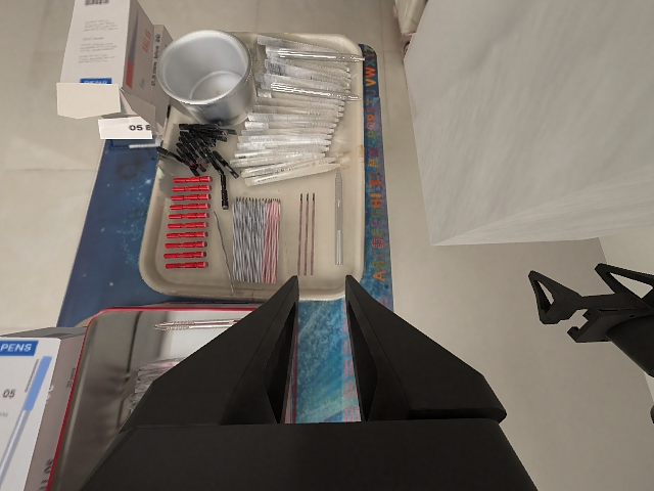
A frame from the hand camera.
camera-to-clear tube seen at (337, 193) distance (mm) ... 249
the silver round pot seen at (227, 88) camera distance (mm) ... 289
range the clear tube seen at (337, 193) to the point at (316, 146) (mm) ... 73
